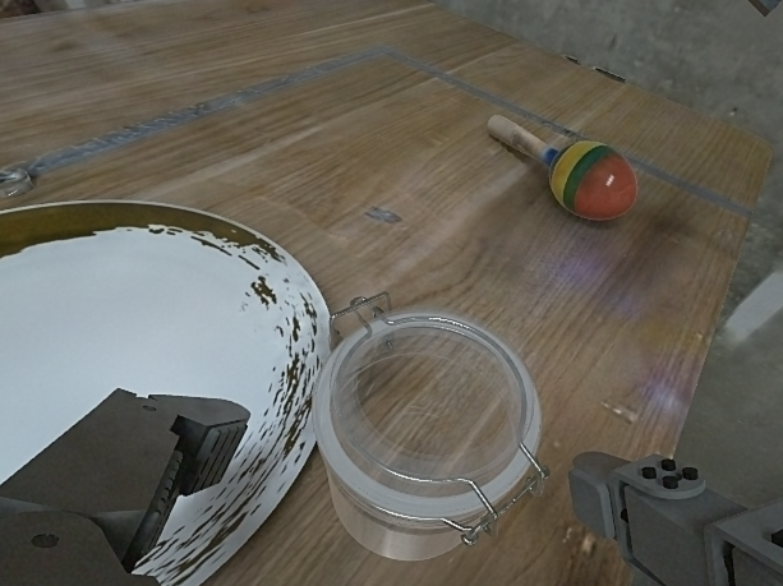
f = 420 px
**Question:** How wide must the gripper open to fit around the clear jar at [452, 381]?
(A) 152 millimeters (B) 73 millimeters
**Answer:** B

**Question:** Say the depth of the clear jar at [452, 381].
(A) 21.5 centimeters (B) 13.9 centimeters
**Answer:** B

